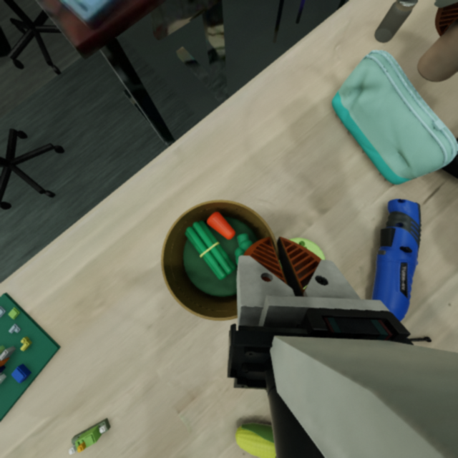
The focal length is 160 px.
planar fingertip move to the teal pouch at 397,134 (cm; positive means left and up): (-21.8, +11.9)
Cam-frame end effector up/down to face the toy carrot at 227,232: up
axial distance tip to the blue electric screwdriver at 404,222 (cm): 8.0
the teal pouch at 397,134 offset from the jaw tips along pointing direction (cm): 15.1
left/right shift for the toy carrot at 227,232 (cm; count left as positive): +5.4
the toy carrot at 227,232 along-axis offset from the jaw tips (cm): 1.5
